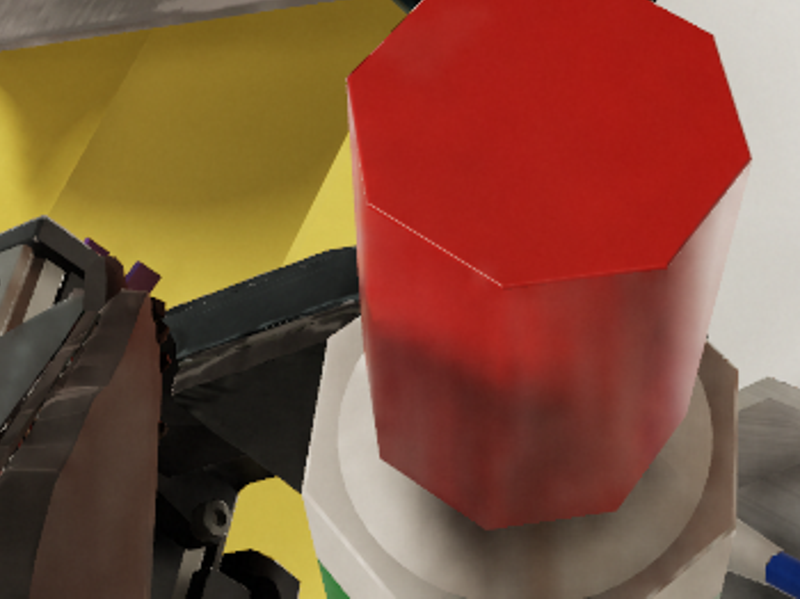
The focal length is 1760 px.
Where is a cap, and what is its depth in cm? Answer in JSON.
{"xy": [488, 142], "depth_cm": 9.9}
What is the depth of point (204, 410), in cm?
17.2
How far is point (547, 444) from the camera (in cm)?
11.0
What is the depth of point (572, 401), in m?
0.106
